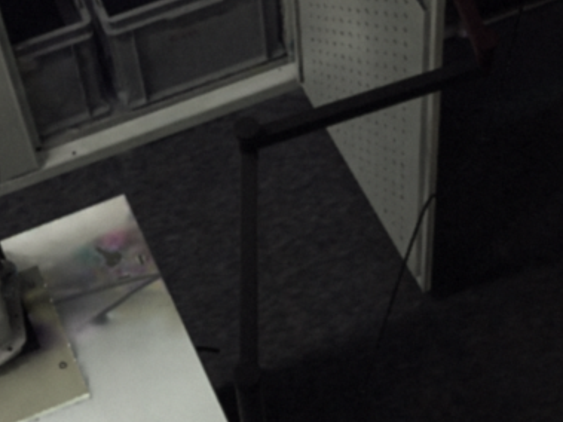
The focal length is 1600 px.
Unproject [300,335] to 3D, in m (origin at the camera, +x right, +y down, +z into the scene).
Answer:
(0.041, 0.260, 3.363)

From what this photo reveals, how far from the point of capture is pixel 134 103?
11.791ft

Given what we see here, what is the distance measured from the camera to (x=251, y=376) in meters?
1.819

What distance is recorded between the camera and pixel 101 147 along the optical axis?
11.795ft

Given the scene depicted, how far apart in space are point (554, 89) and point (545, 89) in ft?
0.067

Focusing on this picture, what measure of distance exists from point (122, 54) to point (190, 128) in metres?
0.293

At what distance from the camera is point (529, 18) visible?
3783 millimetres

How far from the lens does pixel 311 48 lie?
342.7 centimetres

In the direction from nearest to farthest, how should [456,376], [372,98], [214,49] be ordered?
[372,98]
[456,376]
[214,49]

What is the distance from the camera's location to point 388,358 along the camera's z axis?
3.322m

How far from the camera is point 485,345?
3327mm

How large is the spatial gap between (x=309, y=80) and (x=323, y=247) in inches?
14.87

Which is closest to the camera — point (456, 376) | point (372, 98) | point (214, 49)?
point (372, 98)

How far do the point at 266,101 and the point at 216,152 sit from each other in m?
0.178

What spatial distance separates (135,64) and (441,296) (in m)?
0.832

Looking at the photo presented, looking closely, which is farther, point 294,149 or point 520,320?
point 294,149

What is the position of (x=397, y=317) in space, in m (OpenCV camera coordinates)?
(0.244, 0.224, 3.373)

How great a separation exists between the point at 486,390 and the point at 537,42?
3.002ft

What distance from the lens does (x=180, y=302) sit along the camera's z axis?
3.421m

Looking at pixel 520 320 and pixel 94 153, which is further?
pixel 94 153

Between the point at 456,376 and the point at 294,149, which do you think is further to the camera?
the point at 294,149

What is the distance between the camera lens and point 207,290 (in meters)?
3.433

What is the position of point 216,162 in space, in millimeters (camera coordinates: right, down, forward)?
(-147, -109, 3608)
